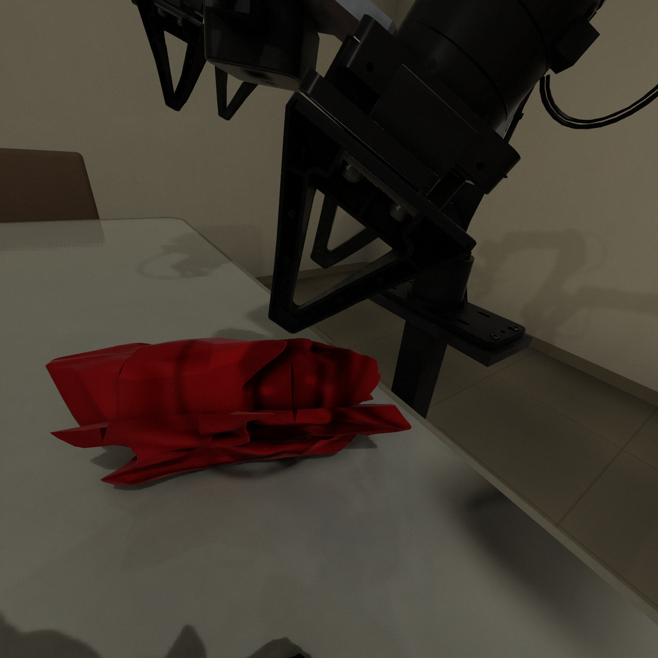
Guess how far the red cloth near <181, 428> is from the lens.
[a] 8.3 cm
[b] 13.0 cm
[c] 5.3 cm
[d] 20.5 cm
[d] 20.5 cm

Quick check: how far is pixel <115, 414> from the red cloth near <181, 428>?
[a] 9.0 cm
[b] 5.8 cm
[b] 5.8 cm

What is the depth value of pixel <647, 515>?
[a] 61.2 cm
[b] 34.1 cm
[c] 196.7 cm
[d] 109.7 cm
[d] 109.7 cm

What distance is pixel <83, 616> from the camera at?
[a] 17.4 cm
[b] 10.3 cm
[a] 17.4 cm

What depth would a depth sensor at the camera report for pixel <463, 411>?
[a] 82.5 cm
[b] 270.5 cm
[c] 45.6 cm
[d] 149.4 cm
[d] 149.4 cm

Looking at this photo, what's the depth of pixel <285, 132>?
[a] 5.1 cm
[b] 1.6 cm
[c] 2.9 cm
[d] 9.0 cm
[d] 9.0 cm

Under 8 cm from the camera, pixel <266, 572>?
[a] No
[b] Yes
[a] No

